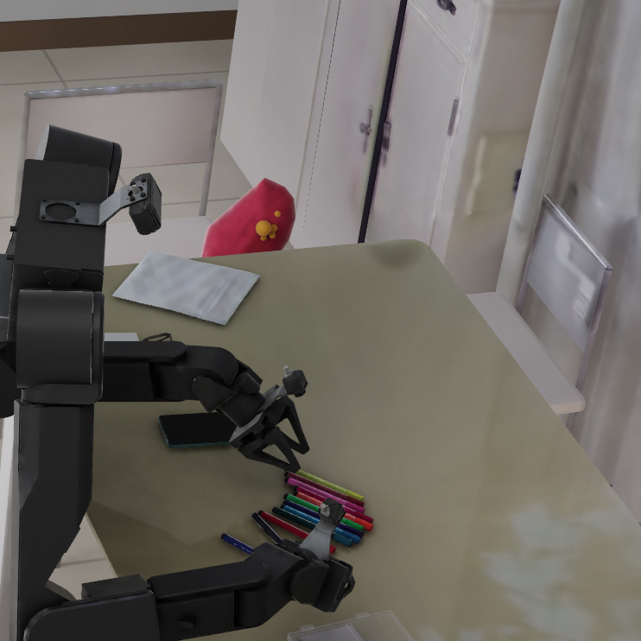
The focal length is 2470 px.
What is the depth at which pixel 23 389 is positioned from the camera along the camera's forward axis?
3022 mm

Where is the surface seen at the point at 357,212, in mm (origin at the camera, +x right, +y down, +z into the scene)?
(78, -230, 5237)

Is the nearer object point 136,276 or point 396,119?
point 136,276

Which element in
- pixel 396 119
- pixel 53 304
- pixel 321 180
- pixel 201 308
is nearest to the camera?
pixel 53 304

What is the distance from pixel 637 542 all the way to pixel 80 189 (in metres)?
1.01

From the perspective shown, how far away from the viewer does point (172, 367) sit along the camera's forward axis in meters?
3.49

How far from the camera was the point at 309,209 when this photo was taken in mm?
5475

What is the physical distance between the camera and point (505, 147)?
4.79 meters

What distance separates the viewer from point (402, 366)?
392.3cm

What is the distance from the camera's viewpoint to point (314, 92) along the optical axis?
5.41 m

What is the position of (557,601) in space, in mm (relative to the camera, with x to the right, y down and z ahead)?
(334, 396, 3483)

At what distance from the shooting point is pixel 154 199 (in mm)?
3143

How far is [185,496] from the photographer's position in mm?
3565

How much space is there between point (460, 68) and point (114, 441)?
1.38 meters

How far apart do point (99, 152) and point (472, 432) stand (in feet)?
2.67

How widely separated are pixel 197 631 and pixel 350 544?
0.45 m

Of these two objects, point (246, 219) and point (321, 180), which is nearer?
point (246, 219)

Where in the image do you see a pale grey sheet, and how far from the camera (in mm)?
[156,283], 4001 mm
